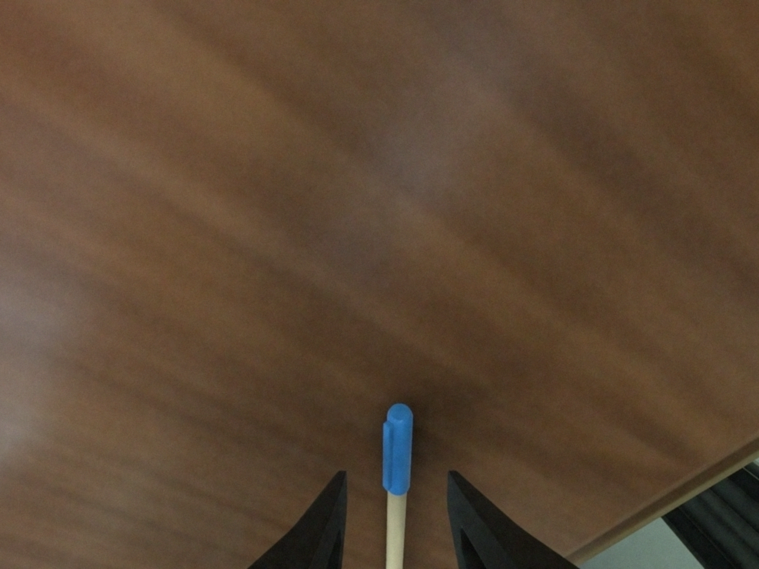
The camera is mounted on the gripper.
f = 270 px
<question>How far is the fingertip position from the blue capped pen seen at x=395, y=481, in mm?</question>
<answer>9 mm</answer>
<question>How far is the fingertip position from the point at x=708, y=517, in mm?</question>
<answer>382 mm</answer>
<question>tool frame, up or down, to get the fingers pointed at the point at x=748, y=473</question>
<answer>down</answer>
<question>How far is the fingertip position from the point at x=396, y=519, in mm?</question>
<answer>31 mm</answer>
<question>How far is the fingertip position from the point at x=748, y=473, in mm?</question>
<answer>373 mm</answer>
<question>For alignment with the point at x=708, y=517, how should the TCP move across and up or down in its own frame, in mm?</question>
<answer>310 mm right / 167 mm down</answer>
